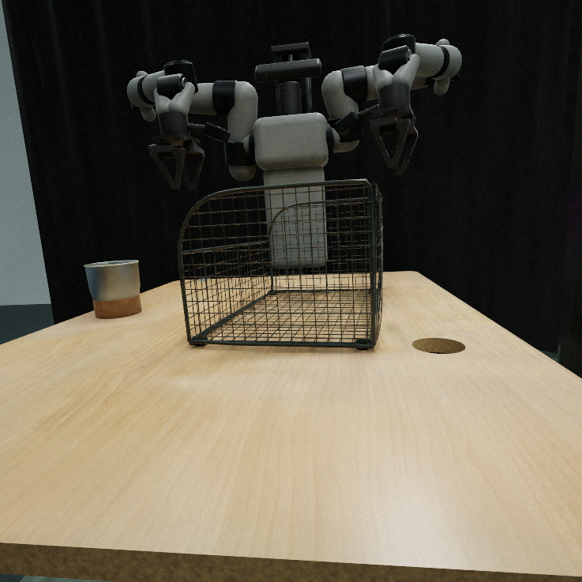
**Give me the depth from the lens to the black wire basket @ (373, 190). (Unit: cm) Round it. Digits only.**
34

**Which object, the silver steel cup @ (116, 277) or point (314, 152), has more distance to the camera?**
point (314, 152)

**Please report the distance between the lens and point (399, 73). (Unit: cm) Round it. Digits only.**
68

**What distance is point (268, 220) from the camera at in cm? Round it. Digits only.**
109

